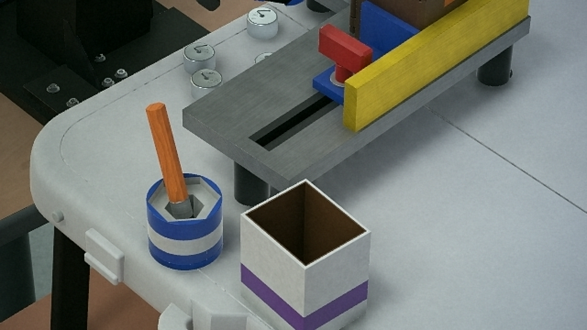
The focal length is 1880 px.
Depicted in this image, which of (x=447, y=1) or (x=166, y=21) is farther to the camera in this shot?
(x=166, y=21)

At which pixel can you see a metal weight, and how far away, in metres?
[262,18], 1.486 metres

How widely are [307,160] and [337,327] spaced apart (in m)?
0.120

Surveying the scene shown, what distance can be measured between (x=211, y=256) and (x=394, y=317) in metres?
0.134

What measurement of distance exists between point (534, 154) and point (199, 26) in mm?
499

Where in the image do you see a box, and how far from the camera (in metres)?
(299, 243), 1.284 metres

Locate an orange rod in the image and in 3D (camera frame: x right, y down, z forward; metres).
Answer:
[170, 178], at (-0.084, 0.009, 1.278)

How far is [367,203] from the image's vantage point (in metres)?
1.349

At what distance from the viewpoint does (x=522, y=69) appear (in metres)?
1.467

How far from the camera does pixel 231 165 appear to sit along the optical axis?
54.22 inches

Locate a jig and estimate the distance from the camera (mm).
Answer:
(294,96), 1343 mm

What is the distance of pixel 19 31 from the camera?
70.42 inches

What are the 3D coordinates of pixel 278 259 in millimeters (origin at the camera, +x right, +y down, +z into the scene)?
(-10, 61, 1211)

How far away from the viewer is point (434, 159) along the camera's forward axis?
1.386 meters

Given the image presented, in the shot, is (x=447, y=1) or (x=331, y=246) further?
(x=447, y=1)

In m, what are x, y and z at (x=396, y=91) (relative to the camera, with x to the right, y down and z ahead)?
(0.073, -0.052, 1.328)

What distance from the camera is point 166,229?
1.271 metres

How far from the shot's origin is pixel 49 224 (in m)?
2.707

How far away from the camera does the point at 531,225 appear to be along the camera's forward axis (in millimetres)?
1334

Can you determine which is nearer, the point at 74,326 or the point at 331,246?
the point at 331,246

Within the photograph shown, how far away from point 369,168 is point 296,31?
171 mm

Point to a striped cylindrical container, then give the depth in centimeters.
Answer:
(181, 247), 127.9 centimeters
